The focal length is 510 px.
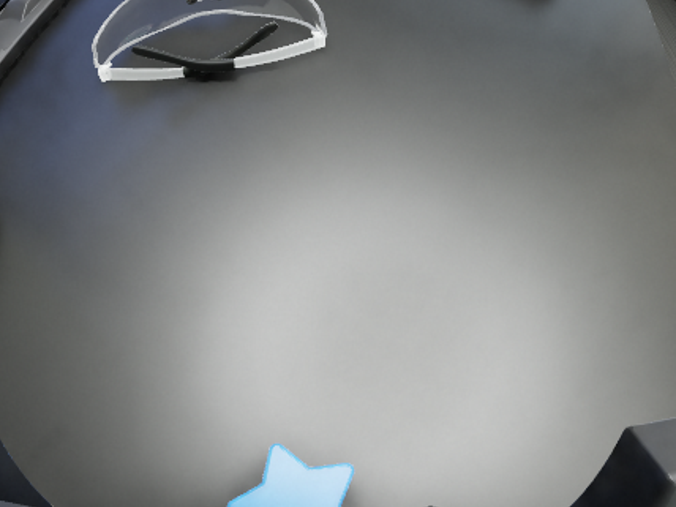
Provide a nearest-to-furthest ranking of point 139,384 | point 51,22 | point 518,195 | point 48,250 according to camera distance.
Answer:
point 139,384
point 48,250
point 518,195
point 51,22

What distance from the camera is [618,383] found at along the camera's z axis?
0.21m

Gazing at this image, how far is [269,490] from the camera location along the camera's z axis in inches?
5.89

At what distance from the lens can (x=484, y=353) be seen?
0.21m

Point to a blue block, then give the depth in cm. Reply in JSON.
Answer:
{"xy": [308, 499], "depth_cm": 14.9}

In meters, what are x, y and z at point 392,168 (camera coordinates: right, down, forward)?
(0.028, -0.044, 0.258)

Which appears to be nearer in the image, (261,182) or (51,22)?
(261,182)

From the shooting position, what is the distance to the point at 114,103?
275 mm

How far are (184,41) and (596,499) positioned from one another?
1.072 feet

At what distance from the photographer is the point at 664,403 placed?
0.20 metres

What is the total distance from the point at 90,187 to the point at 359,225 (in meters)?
0.14

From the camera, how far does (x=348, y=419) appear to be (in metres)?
0.20

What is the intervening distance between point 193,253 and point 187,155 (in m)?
0.06

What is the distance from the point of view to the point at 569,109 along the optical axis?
0.937 feet

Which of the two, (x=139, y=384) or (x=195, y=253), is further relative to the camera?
(x=195, y=253)

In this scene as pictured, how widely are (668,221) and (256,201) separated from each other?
23.2 cm

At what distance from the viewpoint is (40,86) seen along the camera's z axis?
0.929ft

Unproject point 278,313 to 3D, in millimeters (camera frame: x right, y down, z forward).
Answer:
(-26, 26, 220)
